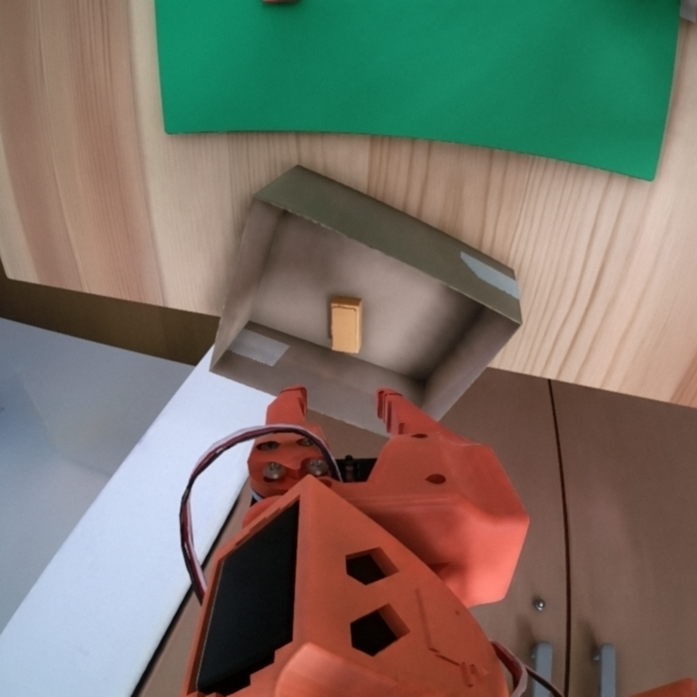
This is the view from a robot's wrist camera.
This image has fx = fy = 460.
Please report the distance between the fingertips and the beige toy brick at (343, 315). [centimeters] The beige toy brick at (343, 315) is 7.4 cm away.
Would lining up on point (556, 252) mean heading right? Yes
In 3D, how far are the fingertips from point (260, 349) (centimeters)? 9.4 cm, roughly.
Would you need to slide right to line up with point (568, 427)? Yes
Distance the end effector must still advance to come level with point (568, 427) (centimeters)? Around 25.7 cm to go.
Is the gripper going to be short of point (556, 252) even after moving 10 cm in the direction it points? No
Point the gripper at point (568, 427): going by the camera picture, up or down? The gripper should go down.
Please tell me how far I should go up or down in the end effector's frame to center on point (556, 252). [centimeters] 5.6 cm up in the tool frame.
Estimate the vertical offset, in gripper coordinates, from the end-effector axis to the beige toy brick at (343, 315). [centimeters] For the arm to point straight at the beige toy brick at (343, 315), its up/down shift in gripper coordinates is 1.3 cm up.
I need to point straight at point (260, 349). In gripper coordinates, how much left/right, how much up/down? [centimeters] In the gripper's frame, pointing the fingers straight at point (260, 349) calls for a shift of 4.4 cm left and 1.1 cm down.
